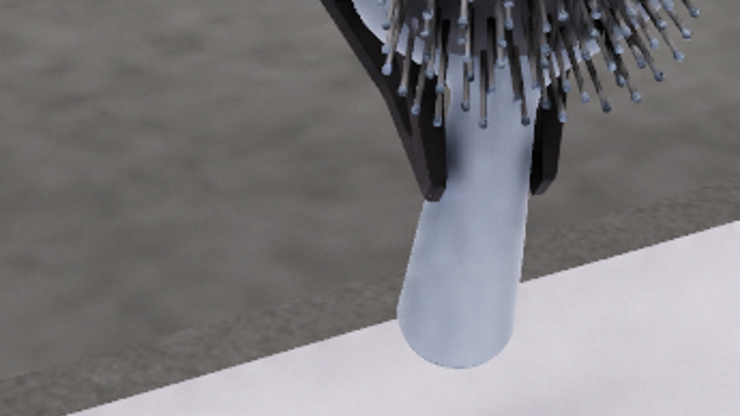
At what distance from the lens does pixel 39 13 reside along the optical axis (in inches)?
91.20

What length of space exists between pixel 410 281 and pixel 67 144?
62.84 inches

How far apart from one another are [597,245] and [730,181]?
193mm

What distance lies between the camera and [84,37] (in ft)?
7.432

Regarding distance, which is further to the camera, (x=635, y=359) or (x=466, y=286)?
(x=635, y=359)

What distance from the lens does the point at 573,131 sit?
208.6 cm

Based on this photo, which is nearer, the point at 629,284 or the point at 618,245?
the point at 629,284

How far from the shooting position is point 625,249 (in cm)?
189.0

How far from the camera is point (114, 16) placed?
2.313 metres

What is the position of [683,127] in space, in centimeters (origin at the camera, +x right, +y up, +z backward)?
(33.6, 8.6, -209.6)

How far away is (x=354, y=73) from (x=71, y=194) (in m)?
0.384

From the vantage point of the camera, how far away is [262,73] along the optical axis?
2.193m

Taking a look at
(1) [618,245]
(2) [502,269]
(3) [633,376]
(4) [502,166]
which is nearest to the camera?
(4) [502,166]

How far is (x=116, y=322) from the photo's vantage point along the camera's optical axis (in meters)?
1.782

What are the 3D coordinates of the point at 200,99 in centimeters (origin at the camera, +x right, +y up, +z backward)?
(-18.5, 11.8, -214.1)

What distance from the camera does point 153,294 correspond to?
1.821 m

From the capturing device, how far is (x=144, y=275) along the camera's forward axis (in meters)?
1.848

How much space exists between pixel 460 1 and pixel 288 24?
1.909 meters

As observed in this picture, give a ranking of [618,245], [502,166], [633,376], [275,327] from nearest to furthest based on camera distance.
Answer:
[502,166] → [633,376] → [275,327] → [618,245]

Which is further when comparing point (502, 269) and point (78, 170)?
point (78, 170)

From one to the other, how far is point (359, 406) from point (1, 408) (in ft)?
3.547

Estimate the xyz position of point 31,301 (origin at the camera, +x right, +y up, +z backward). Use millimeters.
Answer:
(-311, -86, -1811)

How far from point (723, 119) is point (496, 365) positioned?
58.92 inches
